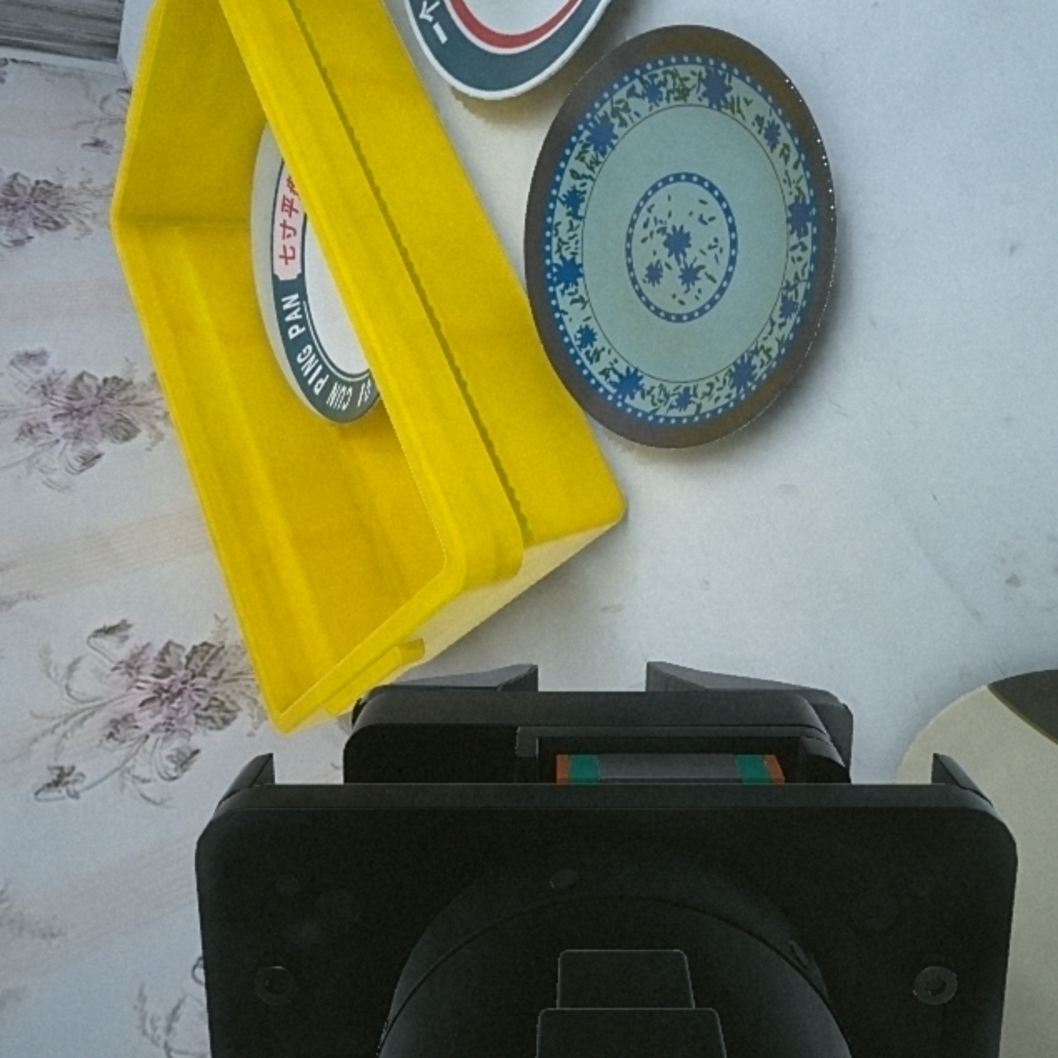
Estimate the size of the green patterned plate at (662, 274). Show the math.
True size ~ 15.1 cm
Edge pixels: (679, 24), (679, 447)
Size in pixels = 447 - 24 = 423 px
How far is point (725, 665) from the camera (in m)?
0.349
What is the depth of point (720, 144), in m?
0.308
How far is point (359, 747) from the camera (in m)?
0.122
